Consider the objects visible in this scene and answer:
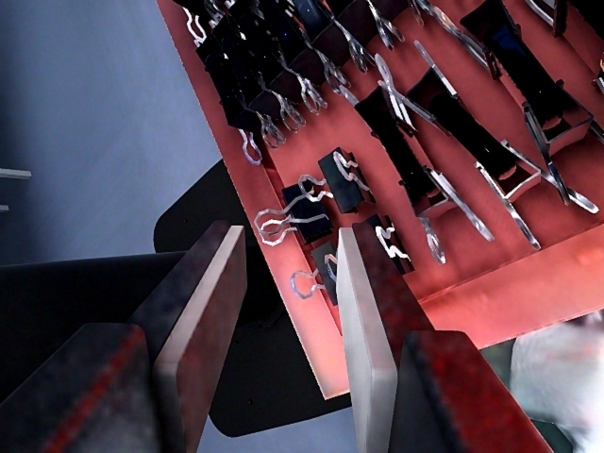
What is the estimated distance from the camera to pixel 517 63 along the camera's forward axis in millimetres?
128

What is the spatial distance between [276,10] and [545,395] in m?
0.265

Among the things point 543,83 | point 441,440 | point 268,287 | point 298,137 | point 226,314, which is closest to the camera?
point 441,440

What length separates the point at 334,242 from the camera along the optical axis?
19.5cm

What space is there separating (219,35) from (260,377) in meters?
0.699

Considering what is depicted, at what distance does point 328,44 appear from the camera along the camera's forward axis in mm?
185

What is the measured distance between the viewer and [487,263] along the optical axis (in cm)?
16.6

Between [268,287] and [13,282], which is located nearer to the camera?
[13,282]

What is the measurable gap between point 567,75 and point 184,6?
0.229m

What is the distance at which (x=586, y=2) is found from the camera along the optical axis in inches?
4.63

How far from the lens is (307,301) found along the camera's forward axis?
207mm

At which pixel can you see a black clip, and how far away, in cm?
(314, 216), 19.8 cm

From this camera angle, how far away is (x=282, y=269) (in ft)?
0.711

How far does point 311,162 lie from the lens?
0.219m

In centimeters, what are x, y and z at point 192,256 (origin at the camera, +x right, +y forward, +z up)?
(-2.1, 6.9, -0.6)

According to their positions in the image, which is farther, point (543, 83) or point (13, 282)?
point (13, 282)

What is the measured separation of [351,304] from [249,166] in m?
0.182

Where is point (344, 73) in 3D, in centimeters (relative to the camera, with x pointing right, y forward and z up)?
(2.5, 20.6, 8.8)
